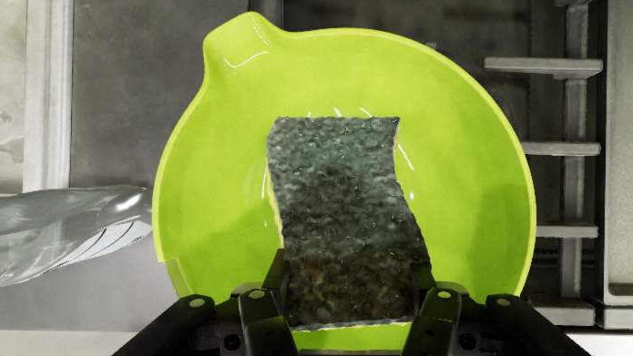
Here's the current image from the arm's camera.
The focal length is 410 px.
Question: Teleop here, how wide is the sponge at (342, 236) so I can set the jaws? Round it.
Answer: About 6 centimeters across.

